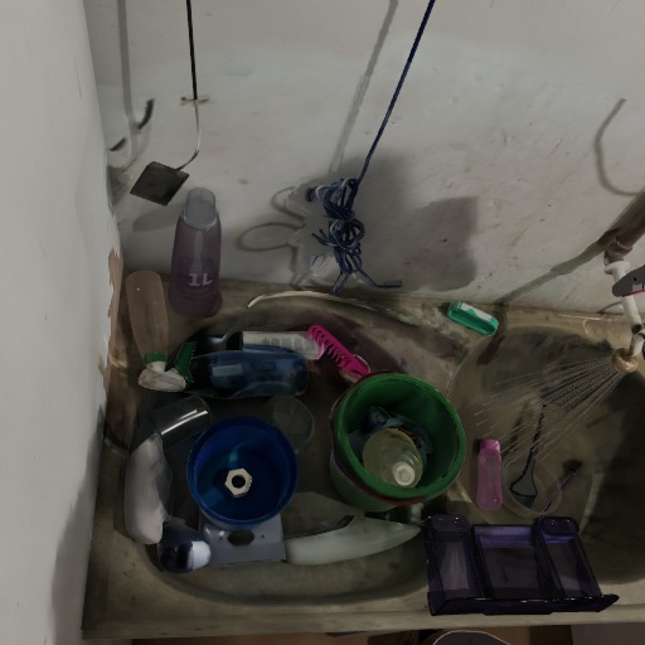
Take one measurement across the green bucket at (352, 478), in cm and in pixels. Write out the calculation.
Actual span ≈ 20.8 cm
Edge pixels: (379, 370), (408, 505)
Span in pixels = √((408 - 379)² + (505 - 370)²) = 138 px
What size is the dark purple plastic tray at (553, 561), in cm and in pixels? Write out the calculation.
Actual span ≈ 25.6 cm
Edge pixels: (427, 565), (589, 565)
Span in pixels = 589 - 427 = 162 px
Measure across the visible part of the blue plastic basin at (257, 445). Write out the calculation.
Actual span ≈ 16.3 cm
Edge pixels: (195, 502), (288, 440)
Span in pixels = √((288 - 195)² + (502 - 440)²) = 112 px
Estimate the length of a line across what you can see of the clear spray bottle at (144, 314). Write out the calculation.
Actual span ≈ 5.9 cm
Edge pixels: (129, 317), (166, 311)
Span in pixels = √((166 - 129)² + (317 - 311)²) = 37 px
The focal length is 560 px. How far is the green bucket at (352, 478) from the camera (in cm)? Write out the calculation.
Distance = focal length × actual span / span in pixels = 560 × 20.8 / 138 = 84.4 cm
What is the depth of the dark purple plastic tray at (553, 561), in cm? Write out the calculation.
Distance = focal length × actual span / span in pixels = 560 × 25.6 / 162 = 88.5 cm
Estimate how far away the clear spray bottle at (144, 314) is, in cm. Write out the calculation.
Distance = focal length × actual span / span in pixels = 560 × 5.9 / 37 = 89.3 cm
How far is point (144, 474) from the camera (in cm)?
83.6
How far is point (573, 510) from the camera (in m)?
1.199
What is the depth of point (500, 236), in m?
0.979
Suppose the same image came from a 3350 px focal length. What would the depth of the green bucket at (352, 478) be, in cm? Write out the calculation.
Distance = focal length × actual span / span in pixels = 3350 × 20.8 / 138 = 504.9 cm
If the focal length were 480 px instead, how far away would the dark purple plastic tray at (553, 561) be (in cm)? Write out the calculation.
Distance = focal length × actual span / span in pixels = 480 × 25.6 / 162 = 75.9 cm
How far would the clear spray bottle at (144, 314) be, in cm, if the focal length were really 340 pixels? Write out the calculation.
Distance = focal length × actual span / span in pixels = 340 × 5.9 / 37 = 54.2 cm
